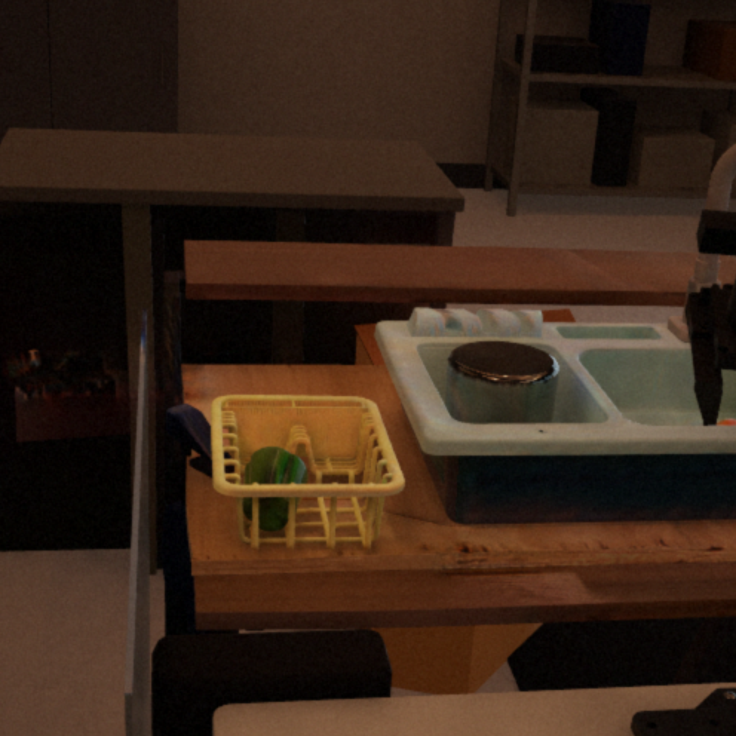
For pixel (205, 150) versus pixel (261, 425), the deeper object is pixel (205, 150).
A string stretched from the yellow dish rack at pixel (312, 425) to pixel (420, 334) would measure 14 centimetres.
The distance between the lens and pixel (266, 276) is 127 centimetres.
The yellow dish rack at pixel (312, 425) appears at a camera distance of 104 centimetres.
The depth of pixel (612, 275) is 135 centimetres.
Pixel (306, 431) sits 103 centimetres from the camera.
